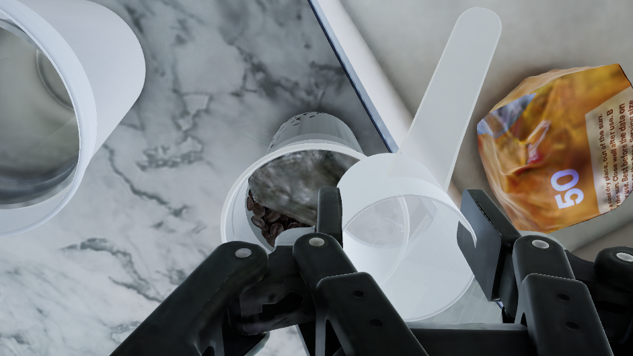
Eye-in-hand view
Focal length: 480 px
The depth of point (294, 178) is 23.7 centimeters.
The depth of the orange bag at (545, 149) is 28.8 centimeters.
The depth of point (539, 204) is 30.7 centimeters.
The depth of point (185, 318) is 9.5 centimeters.
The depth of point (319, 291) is 10.2 centimeters.
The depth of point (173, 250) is 39.2 centimeters.
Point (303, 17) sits 32.2 centimeters from the camera.
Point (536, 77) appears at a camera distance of 32.2 centimeters.
